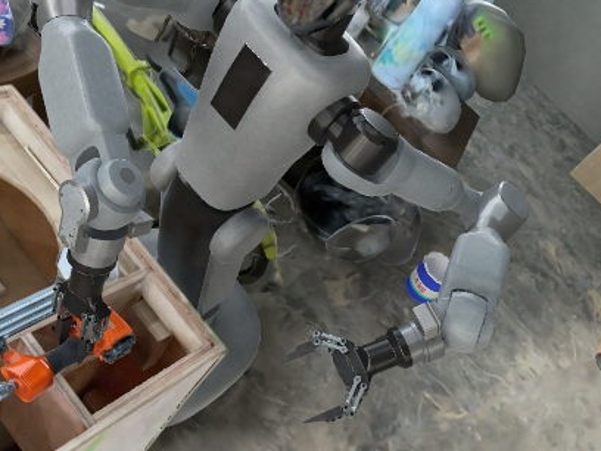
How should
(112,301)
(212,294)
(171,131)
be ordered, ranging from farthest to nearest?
(171,131) > (212,294) > (112,301)

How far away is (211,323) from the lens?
180.3cm

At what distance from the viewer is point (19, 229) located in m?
1.50

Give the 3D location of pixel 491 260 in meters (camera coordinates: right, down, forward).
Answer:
(0.326, 0.060, 1.087)

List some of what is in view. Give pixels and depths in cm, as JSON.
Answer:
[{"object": "orange nail gun", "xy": [28, 378], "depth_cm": 88.0}]

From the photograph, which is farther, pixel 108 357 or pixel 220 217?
pixel 220 217

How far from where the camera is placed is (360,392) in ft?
3.08

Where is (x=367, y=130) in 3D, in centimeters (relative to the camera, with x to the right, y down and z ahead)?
(10.9, -15.5, 104.9)

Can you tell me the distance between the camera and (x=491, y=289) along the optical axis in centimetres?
103.6

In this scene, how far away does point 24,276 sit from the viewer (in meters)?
1.47

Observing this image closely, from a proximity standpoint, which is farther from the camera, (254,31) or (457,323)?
(254,31)

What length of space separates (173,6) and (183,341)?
0.60 meters

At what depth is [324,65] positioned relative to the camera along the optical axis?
41.58 inches

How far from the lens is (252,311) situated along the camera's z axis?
6.344 feet

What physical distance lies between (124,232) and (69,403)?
327mm

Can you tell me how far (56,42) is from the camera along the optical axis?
84.0 centimetres

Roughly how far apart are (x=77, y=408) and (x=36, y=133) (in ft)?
2.00

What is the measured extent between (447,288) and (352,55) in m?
0.43
